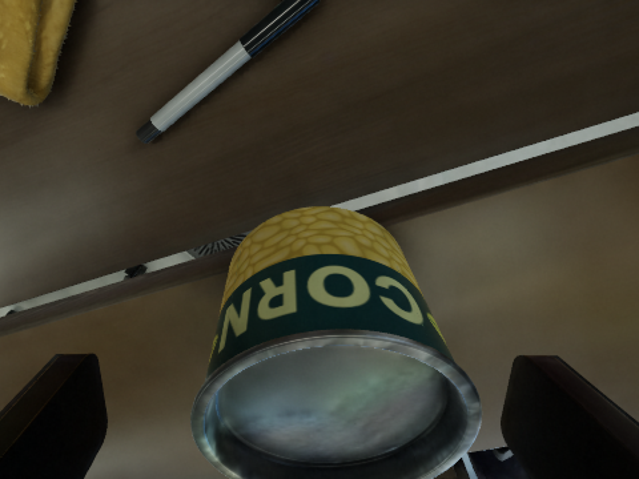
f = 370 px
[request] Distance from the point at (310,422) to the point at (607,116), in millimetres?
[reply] Approx. 260 mm.
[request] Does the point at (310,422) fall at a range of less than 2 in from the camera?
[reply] No.
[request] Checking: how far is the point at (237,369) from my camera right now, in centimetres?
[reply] Approx. 7.3 cm.
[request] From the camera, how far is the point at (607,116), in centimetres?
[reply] Approx. 24.6 cm.
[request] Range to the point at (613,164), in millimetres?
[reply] Approx. 119 mm.
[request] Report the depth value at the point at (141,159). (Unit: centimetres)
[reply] Approx. 23.3 cm.
